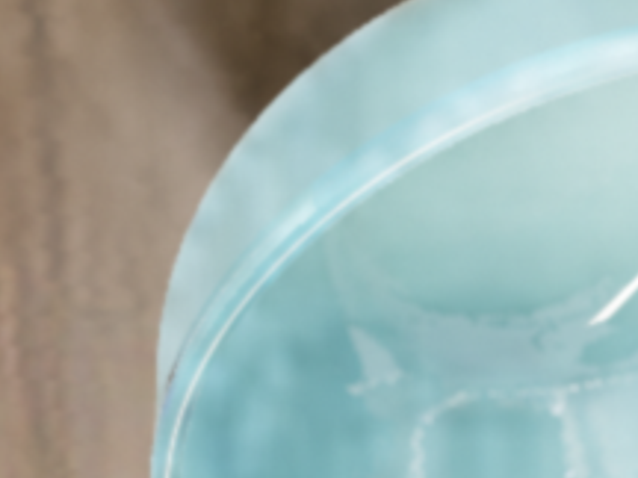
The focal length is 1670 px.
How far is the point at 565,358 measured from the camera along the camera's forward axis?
0.180 meters

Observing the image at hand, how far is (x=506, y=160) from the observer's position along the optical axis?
0.163 m

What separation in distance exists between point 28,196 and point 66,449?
0.128 feet

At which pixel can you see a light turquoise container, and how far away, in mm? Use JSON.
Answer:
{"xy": [512, 213], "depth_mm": 168}

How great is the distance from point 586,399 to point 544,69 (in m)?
0.074

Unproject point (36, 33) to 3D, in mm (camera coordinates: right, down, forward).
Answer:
(-27, -20, 160)

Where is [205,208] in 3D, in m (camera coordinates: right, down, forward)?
(-0.009, -0.002, 0.134)

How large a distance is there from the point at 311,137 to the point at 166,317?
0.022 meters

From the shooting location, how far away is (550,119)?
6.33 inches

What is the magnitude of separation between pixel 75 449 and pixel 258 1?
0.219ft

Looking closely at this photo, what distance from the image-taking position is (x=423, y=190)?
164 mm

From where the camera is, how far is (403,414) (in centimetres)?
17.6

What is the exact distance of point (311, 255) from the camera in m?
0.164

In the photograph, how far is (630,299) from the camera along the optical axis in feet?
0.585

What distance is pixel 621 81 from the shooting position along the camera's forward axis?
159 mm
